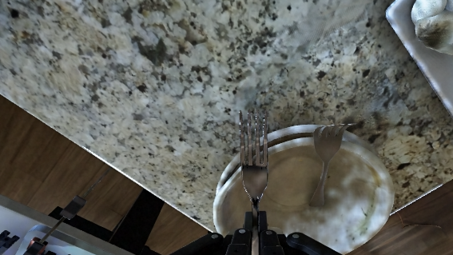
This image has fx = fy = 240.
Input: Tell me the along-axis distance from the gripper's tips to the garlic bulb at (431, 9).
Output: 1.9 centimeters more.
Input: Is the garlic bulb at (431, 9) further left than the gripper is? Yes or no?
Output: No
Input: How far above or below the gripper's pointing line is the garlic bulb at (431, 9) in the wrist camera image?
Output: 17.7 centimeters up relative to the gripper axis.
